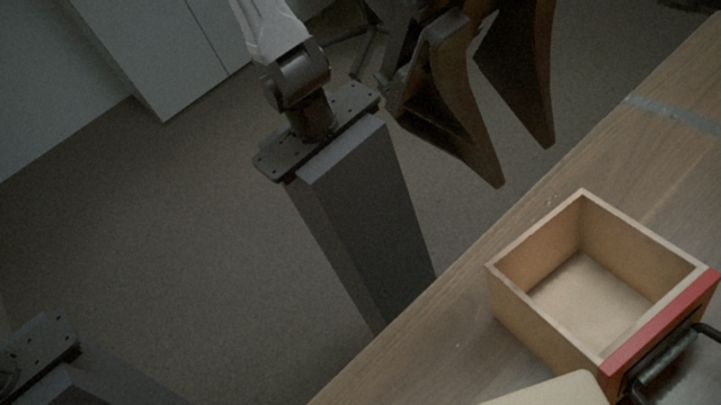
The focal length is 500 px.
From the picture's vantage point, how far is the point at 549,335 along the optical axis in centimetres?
38.5

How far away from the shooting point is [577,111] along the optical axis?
5.842 feet

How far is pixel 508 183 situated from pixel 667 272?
1.30 meters

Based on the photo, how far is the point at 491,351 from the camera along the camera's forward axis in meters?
0.46

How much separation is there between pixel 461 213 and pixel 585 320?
3.956 ft

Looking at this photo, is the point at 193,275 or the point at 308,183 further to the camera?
the point at 193,275

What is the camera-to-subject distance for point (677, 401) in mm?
393

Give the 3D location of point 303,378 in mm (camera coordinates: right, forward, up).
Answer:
(-163, 1436, -504)

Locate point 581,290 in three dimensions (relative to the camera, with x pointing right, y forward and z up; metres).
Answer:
(0.205, 0.466, -0.082)

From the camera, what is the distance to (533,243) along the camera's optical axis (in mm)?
431

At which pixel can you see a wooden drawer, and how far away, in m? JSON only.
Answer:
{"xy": [620, 272], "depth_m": 0.455}

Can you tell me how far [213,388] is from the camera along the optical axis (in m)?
1.50

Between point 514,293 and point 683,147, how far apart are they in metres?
0.30

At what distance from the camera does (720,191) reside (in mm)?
493

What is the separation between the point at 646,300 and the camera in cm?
44.4

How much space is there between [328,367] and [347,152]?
928mm

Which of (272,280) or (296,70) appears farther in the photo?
(272,280)

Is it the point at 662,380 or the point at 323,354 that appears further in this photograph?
the point at 323,354
